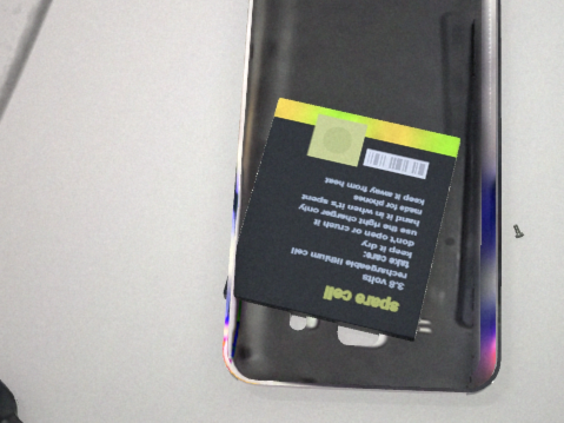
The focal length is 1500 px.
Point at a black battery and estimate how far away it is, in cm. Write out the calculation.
Pixel: (298, 250)
Endpoints: (319, 319), (366, 116)
Apparent span = √((366 − 319)² + (319 − 116)²) = 208 px
Real span ≈ 5.9 cm
Depth = focal length × real span ÷ apparent span = 1500 × 5.9 ÷ 208 = 42.5 cm
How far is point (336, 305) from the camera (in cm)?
39.2
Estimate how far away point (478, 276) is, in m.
0.40
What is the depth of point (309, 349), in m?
0.39
